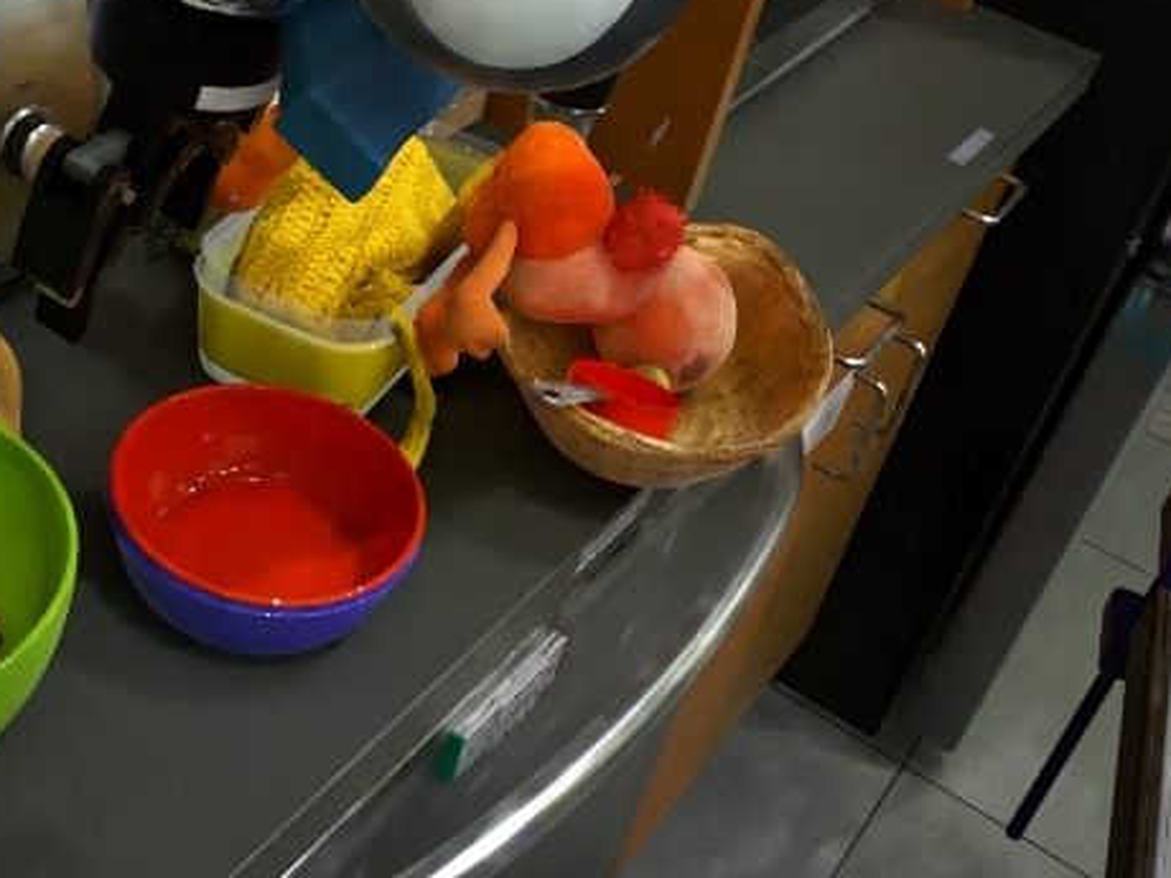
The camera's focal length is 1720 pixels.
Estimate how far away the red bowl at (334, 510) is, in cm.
77.4
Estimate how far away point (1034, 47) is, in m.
1.54
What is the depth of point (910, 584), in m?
1.88
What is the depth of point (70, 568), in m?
0.64
